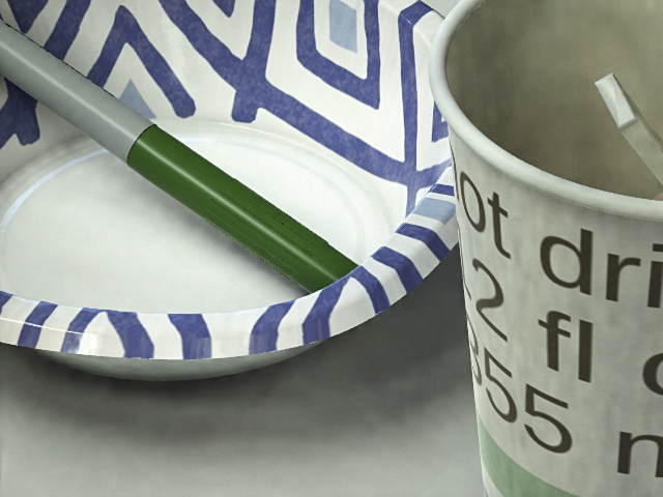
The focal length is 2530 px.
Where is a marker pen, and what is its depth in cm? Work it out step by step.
Position in the image: (52, 89)
Edge pixels: (52, 110), (78, 72)
Span in the image = √((78 − 52)² + (110 − 72)²) = 46 px
Actual span ≈ 1.1 cm
Distance from the camera = focal length × actual span ÷ span in the image = 2530 × 1.1 ÷ 46 = 60.5 cm
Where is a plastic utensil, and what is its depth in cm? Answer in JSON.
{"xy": [646, 148], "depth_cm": 37.4}
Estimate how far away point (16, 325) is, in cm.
51.5
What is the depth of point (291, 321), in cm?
51.5
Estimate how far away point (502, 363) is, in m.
0.459
